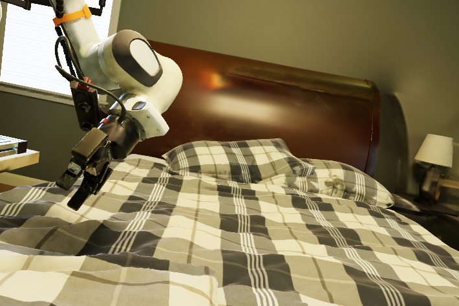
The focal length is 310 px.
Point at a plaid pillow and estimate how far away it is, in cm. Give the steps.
Pixel: (181, 158)
Edge pixels: (170, 164), (299, 159)
Apparent span = sqrt((299 - 170)^2 + (164 - 159)^2) = 129 px
True span: about 64.9 cm
Distance = focal length * true span / apparent span = 310 * 64.9 / 129 = 156.0 cm
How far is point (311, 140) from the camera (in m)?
1.953
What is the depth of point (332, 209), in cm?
124.2
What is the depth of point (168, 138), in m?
1.999
